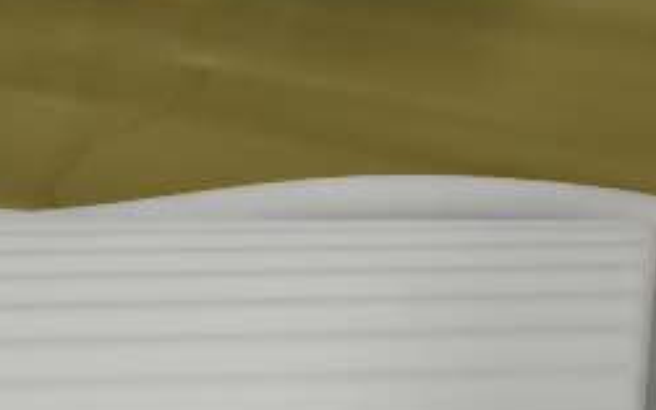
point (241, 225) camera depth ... 11.5 cm
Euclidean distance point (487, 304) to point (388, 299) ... 0.8 cm
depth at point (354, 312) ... 10.1 cm
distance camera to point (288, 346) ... 9.9 cm
